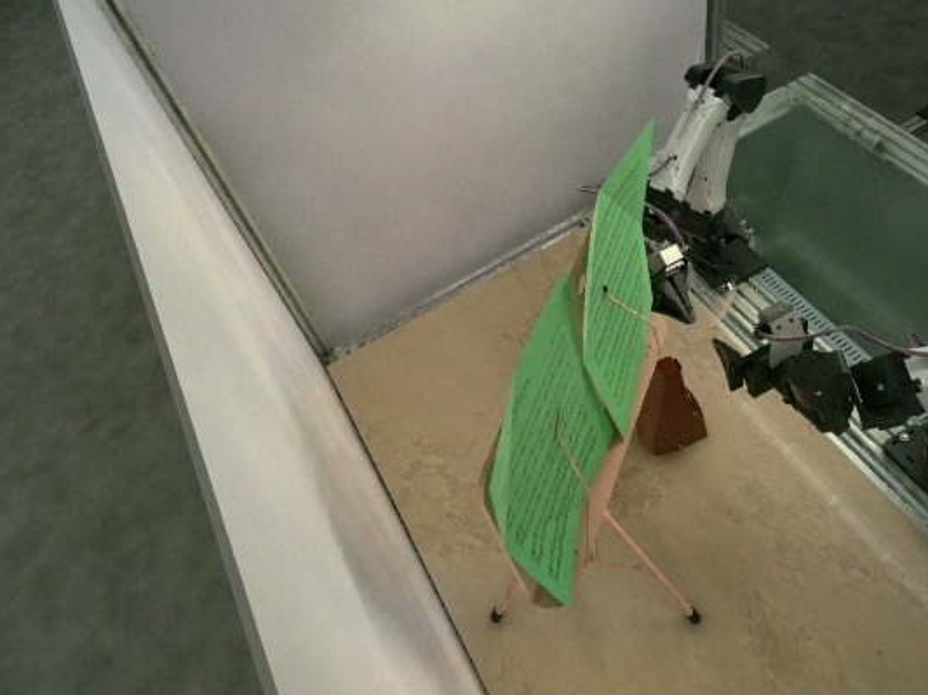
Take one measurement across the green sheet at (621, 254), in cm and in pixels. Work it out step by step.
True size ≈ 28.0 cm
Endpoints: (610, 412), (629, 149)
Apparent size = sqrt((629 - 610)^2 + (412 - 149)^2) = 264 px
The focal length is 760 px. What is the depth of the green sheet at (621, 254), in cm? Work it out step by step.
Distance = focal length * true size / apparent size = 760 * 28.0 / 264 = 80.6 cm
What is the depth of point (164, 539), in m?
2.32
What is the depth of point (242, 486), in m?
0.39
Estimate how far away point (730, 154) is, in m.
1.35
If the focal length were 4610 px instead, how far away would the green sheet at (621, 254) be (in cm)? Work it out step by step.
Distance = focal length * true size / apparent size = 4610 * 28.0 / 264 = 488.9 cm
